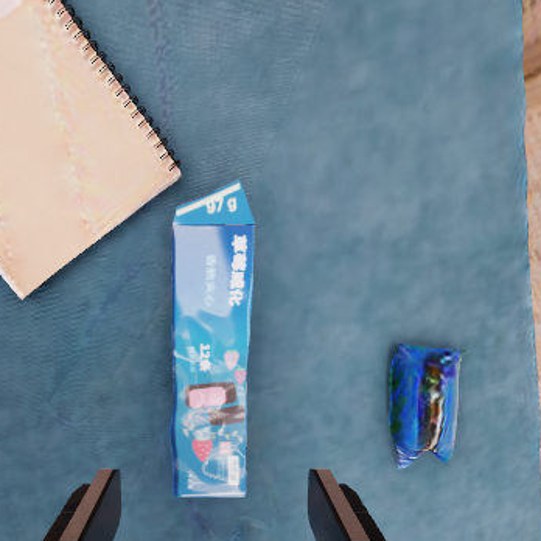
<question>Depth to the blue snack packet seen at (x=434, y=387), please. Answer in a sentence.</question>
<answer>Along the camera's viewing axis, the blue snack packet seen at (x=434, y=387) is 11.4 inches out.</answer>
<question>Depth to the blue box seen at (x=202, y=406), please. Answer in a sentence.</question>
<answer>Along the camera's viewing axis, the blue box seen at (x=202, y=406) is 9.2 inches out.</answer>
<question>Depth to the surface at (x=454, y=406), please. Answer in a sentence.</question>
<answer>Along the camera's viewing axis, the surface at (x=454, y=406) is 12.0 inches out.</answer>
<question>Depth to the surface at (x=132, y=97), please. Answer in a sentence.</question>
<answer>Along the camera's viewing axis, the surface at (x=132, y=97) is 9.8 inches out.</answer>
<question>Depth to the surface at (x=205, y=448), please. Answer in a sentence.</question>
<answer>Along the camera's viewing axis, the surface at (x=205, y=448) is 9.3 inches out.</answer>
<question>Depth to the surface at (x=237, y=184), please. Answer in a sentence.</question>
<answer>Along the camera's viewing axis, the surface at (x=237, y=184) is 9.1 inches out.</answer>
